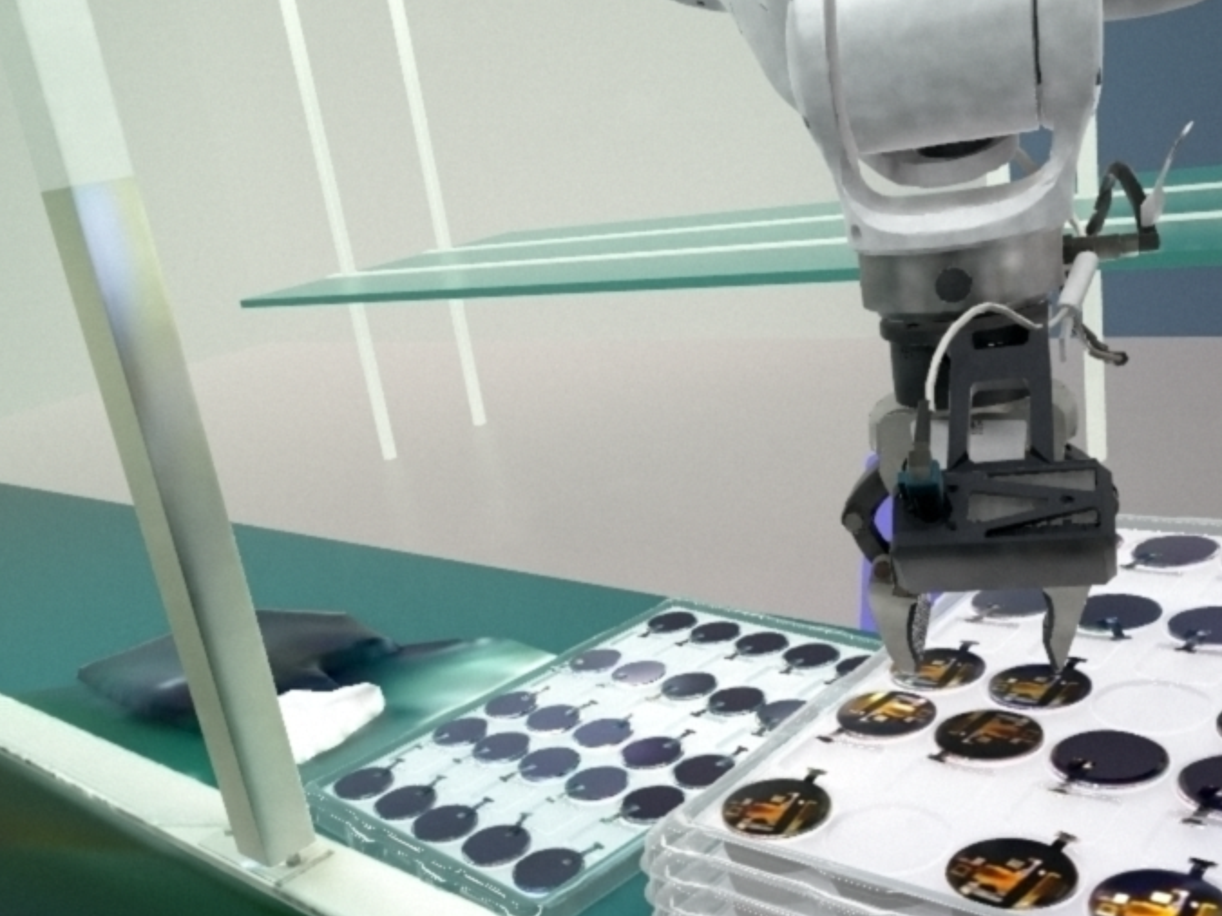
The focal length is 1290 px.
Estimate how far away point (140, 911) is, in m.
0.851
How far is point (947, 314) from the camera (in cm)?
46.7
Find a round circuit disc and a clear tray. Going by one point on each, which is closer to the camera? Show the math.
Round circuit disc: at (994, 873), depth: about 46.4 cm
Clear tray: at (549, 915), depth: about 74.2 cm
Depths: 46.4 < 74.2
Answer: round circuit disc
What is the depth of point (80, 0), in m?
0.696
